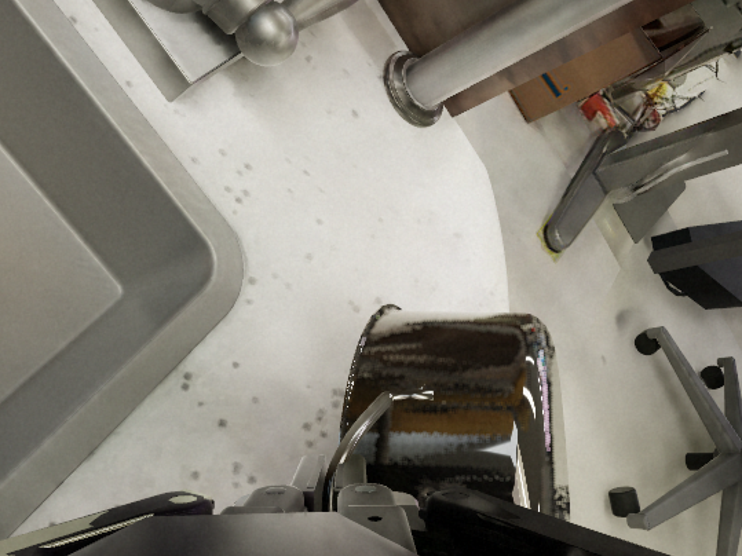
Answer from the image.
<question>how far in front of the tool tip is the tap lever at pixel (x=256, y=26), along the approach
Tell me briefly.</question>
<answer>Roughly 5.7 cm ahead of the tips.</answer>
<question>If I want the fingers aimed exactly at the tap lever, how do I shift them without going forward? Reply in plain English.</question>
<answer>3.3 cm to the left and 15.7 cm up in the tool frame.</answer>
